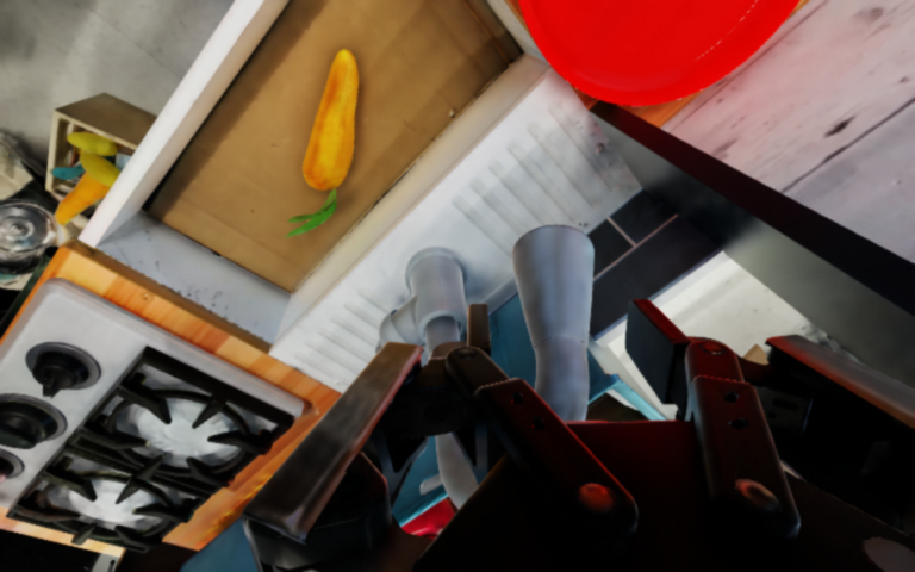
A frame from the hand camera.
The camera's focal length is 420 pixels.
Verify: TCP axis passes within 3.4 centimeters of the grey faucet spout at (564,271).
Yep
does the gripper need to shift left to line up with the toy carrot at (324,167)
Yep
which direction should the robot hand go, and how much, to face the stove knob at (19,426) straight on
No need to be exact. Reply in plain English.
40 centimeters to the left and 16 centimeters down, roughly.
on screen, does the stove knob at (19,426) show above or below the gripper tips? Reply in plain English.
The stove knob at (19,426) appears below the gripper tips in the photo.
